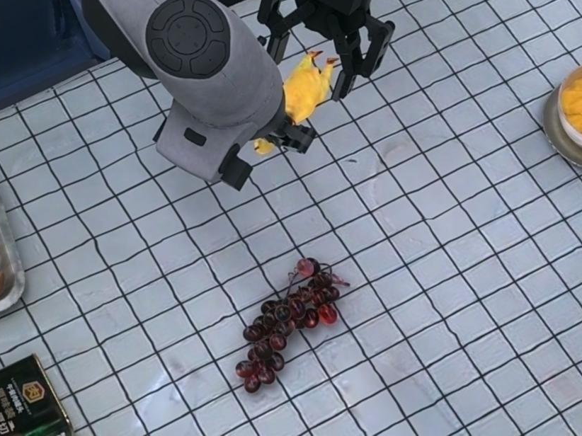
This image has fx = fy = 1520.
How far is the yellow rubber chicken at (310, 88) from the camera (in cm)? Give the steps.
Real span ≈ 4.3 cm
Edges: (290, 75), (324, 97)
Span in pixels = √((324 - 290)² + (97 - 75)²) = 40 px
Depth = focal length · real span / span in pixels = 1520 · 4.3 / 40 = 163.4 cm
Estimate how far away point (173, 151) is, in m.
1.366
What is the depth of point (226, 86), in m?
1.253
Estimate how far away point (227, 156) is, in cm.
136.3
